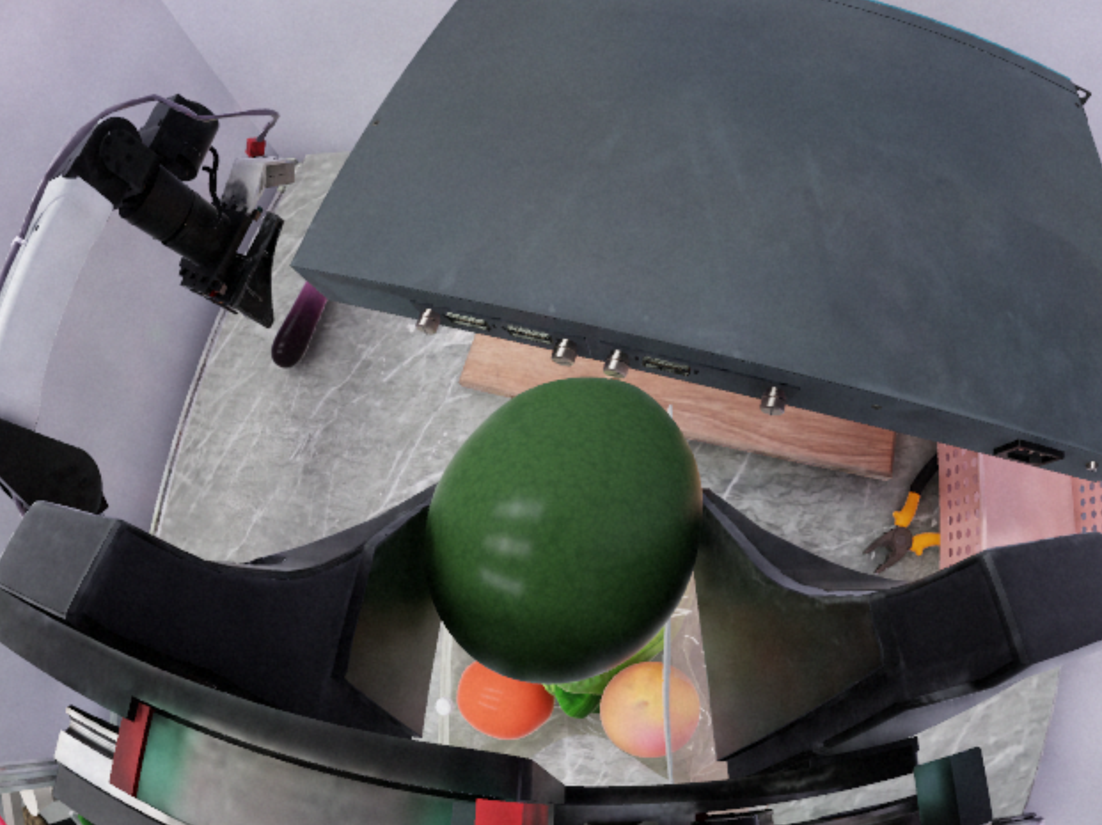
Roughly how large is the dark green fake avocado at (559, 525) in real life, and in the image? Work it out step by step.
True span ≈ 6.0 cm
Edges: (470, 435), (662, 628)
Span in the image = √((662 − 470)² + (628 − 435)²) = 272 px
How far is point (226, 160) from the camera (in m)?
0.631
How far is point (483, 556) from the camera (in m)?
0.098
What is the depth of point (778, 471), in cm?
49.0
